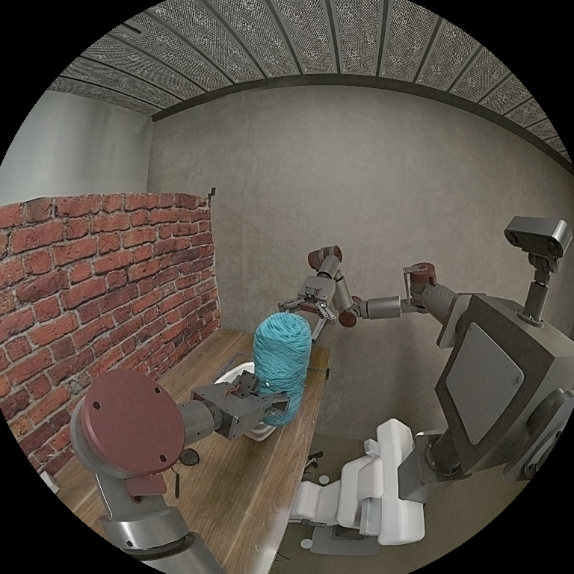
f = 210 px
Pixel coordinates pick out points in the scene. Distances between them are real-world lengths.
Distance from the spot at (459, 294) to the spot at (409, 300)?

267 mm

Length of the straight line joining the spot at (258, 173) and the spot at (161, 232)?

602 mm

From this vantage point, how far off is the spot at (161, 232)?

809 mm

Tell me how far into the scene the spot at (418, 341) sits, measured from the camera.

1069 mm

distance from camera to the spot at (390, 400)?

1216 mm

the depth at the spot at (459, 294)?

412 mm

The spot at (261, 176) and the spot at (418, 341): distance?

1293 mm

